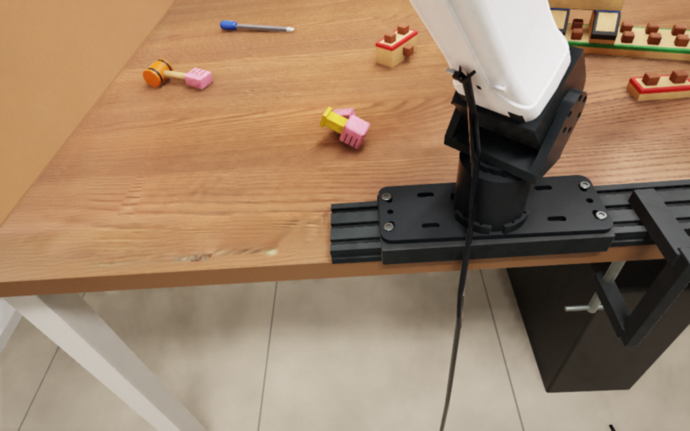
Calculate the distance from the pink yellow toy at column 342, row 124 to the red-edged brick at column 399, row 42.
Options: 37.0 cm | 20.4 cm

20.4 cm

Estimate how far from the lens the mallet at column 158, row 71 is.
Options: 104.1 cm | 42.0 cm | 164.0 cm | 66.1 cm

66.1 cm

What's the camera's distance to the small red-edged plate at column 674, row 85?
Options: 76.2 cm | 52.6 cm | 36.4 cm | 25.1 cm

52.6 cm

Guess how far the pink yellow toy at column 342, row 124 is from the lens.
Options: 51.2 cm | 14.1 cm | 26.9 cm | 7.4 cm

51.2 cm

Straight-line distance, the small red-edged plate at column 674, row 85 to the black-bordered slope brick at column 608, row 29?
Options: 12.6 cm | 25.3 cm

12.6 cm

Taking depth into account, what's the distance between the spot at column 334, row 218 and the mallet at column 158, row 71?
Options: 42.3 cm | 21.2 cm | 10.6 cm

42.3 cm

